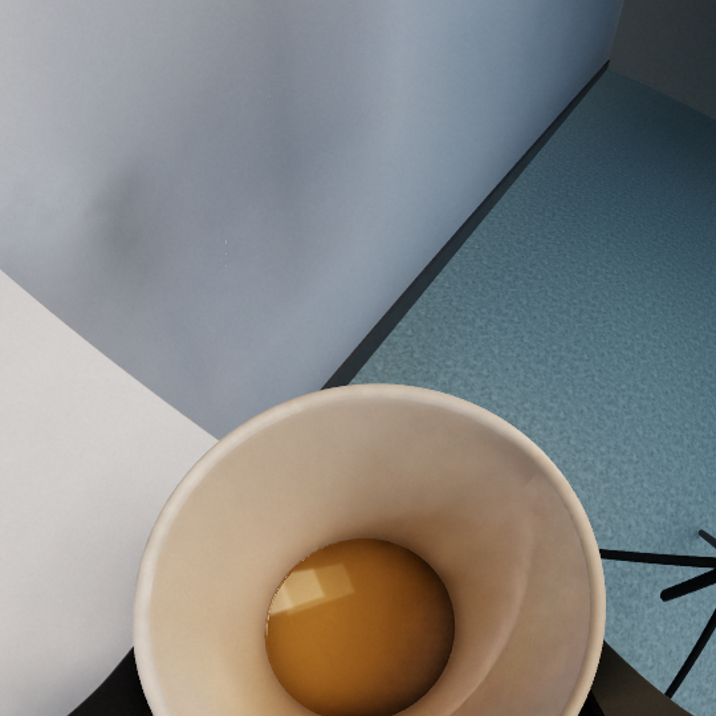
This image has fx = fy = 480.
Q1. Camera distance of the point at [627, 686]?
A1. I'd estimate 5.7 centimeters.

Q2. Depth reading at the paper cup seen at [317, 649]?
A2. That's 11.3 centimeters.

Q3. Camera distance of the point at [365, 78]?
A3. Maybe 58.3 centimeters.

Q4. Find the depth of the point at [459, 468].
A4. 9.2 centimeters from the camera.

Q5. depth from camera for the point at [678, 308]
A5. Somewhere near 131.2 centimeters.

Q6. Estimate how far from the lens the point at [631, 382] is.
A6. It's about 112.5 centimeters away.

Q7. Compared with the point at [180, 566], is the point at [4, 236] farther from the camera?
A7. yes

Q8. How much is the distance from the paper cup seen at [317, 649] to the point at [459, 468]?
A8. It comes to 6.8 centimeters.

